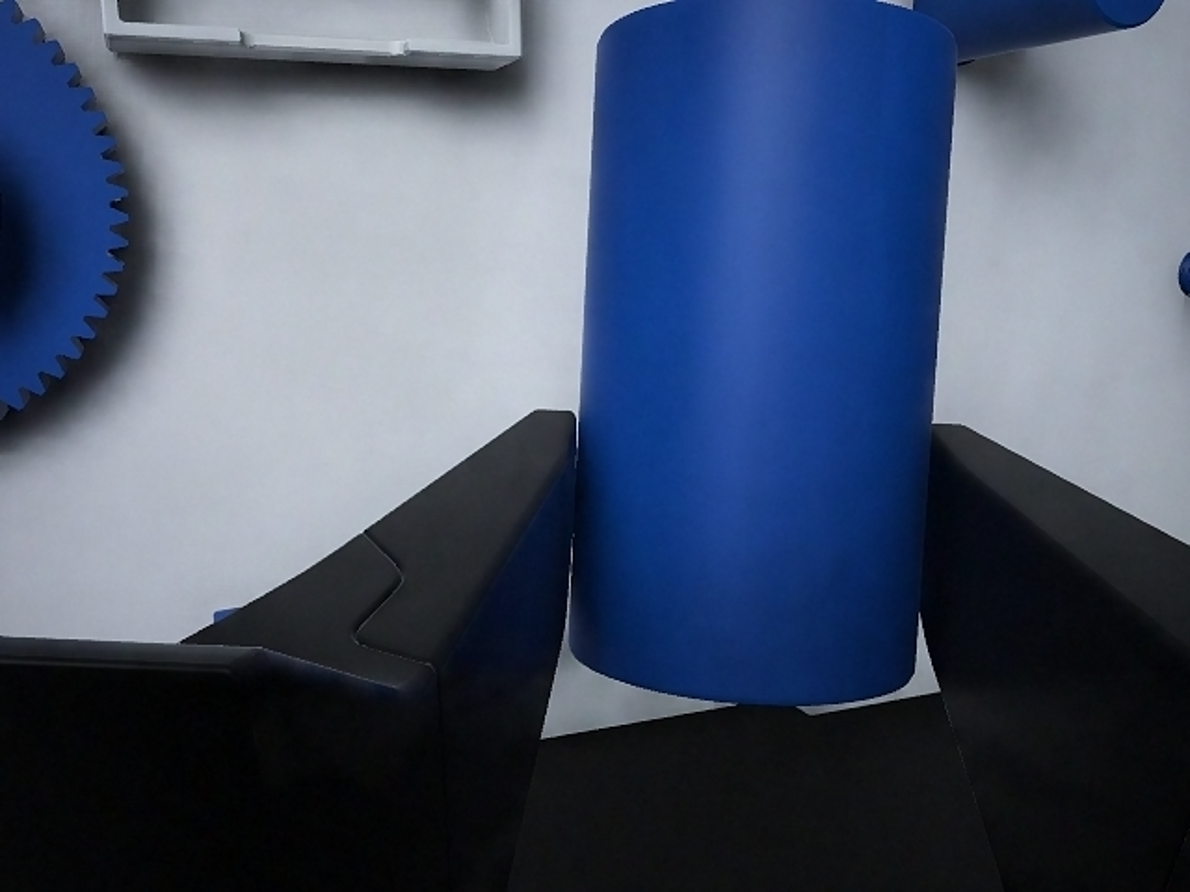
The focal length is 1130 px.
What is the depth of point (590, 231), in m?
0.104
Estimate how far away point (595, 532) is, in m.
0.101
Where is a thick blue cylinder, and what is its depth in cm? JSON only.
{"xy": [705, 547], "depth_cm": 9.3}
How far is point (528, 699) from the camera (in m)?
0.089
